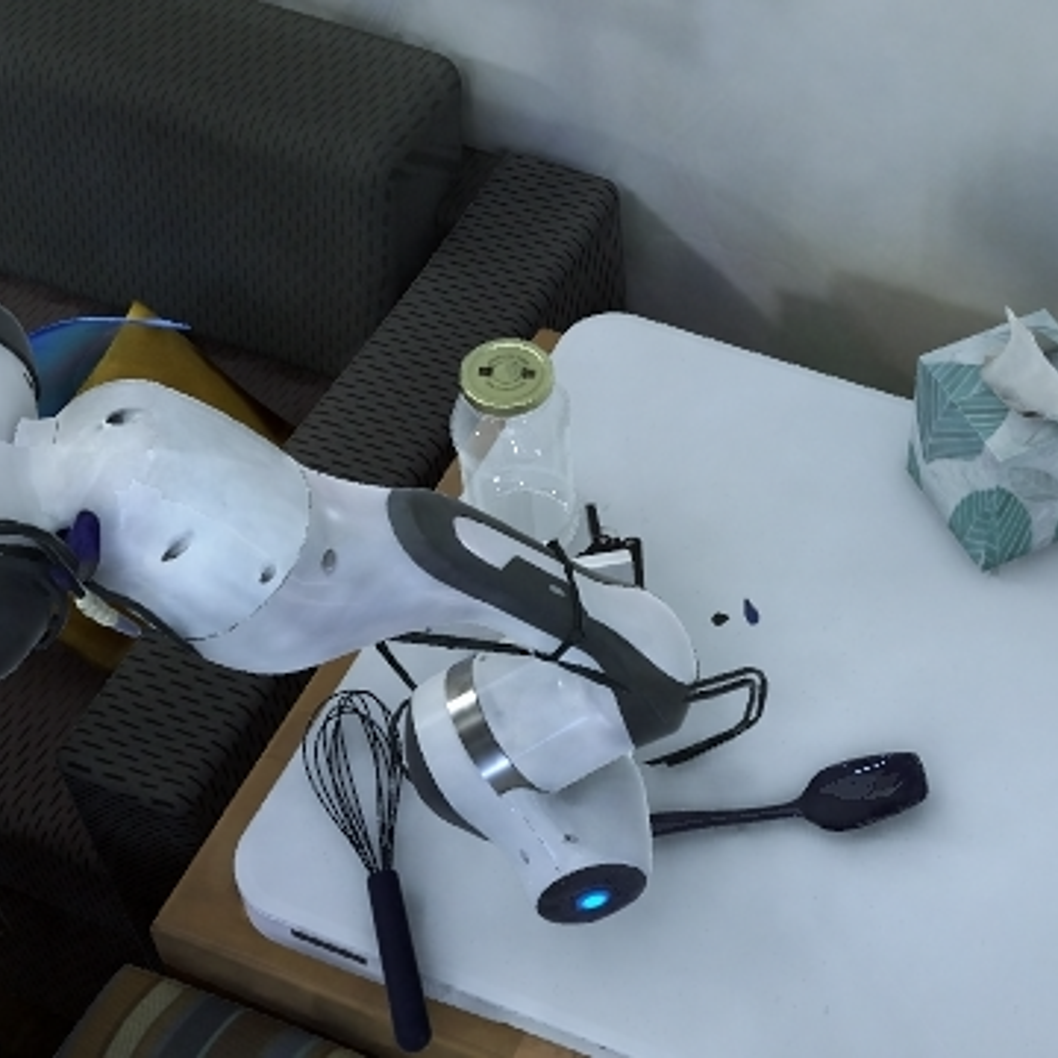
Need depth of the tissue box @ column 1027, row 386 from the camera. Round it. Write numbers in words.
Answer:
one hundred fifty-two centimetres
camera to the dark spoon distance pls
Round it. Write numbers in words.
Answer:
one hundred forty-eight centimetres
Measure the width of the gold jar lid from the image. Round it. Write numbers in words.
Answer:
seven centimetres
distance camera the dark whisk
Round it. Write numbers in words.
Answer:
one hundred thirty-seven centimetres
